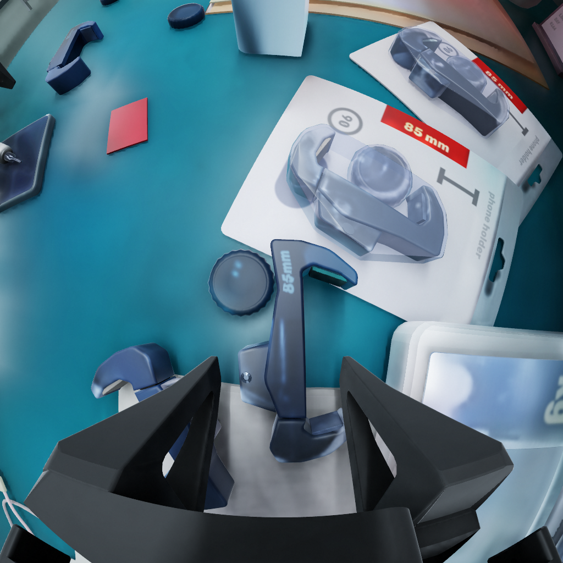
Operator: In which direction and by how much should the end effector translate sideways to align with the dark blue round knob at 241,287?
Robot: My estimate is 2 centimetres left.
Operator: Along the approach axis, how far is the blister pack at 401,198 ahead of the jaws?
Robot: 4 centimetres in the pointing direction.
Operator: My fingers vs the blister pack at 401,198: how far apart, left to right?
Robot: Looks like 6 centimetres right.
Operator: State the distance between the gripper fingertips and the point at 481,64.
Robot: Around 29 centimetres to the point at 481,64.
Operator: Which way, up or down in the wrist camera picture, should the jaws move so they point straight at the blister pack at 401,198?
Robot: Up from the camera's view.
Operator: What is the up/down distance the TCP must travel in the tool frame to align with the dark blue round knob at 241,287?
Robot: 2 centimetres up in the tool frame.
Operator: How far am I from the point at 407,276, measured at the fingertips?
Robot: 8 centimetres in a straight line.
